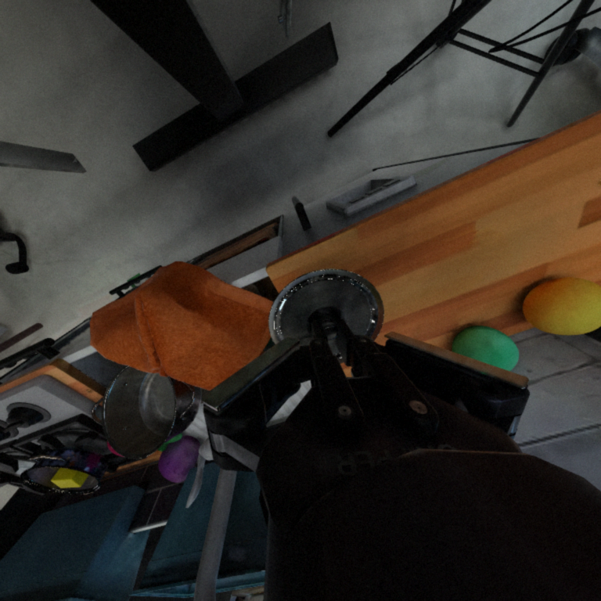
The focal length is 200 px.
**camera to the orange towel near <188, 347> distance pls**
229 mm

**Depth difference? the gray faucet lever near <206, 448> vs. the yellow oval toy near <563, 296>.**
81 mm

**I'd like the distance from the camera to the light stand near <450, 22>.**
348 mm

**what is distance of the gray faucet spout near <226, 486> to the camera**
252 mm

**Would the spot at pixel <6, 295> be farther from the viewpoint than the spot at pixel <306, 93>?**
yes

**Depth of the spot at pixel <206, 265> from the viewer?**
458 mm

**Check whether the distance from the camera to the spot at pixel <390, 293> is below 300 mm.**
yes

